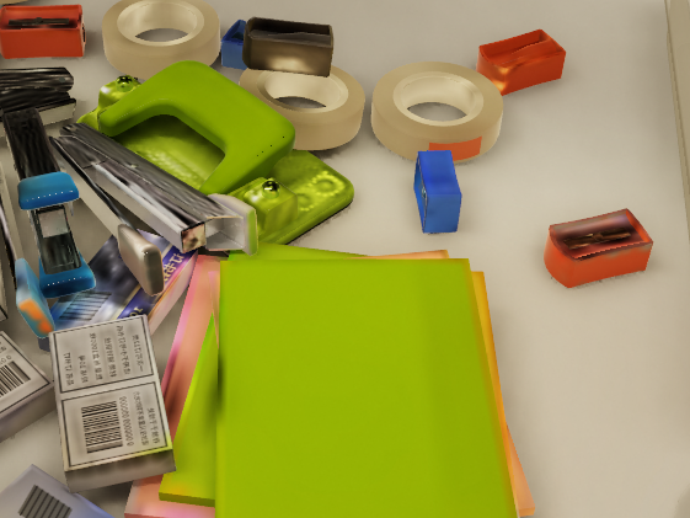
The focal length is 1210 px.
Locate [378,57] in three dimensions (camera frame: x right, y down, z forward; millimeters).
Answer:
(14, -83, 498)

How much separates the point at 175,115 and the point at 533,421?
17.0 cm

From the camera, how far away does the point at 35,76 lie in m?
0.45

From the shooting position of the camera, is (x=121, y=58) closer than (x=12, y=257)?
No

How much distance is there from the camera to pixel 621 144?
0.46 m

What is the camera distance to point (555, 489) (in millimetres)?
346

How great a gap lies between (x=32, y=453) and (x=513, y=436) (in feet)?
0.46

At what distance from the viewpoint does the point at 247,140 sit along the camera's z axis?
415 millimetres

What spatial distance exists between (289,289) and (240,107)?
9.0 cm

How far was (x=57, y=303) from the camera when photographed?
376 millimetres

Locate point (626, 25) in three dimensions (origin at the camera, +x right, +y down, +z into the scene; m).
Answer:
(0.123, -0.102, 0.524)

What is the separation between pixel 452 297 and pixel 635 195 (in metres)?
0.11

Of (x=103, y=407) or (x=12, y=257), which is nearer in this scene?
(x=103, y=407)

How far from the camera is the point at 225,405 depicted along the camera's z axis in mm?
333

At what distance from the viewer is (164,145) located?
0.44m

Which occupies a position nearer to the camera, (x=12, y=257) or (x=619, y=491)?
(x=619, y=491)

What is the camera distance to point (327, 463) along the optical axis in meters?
0.32
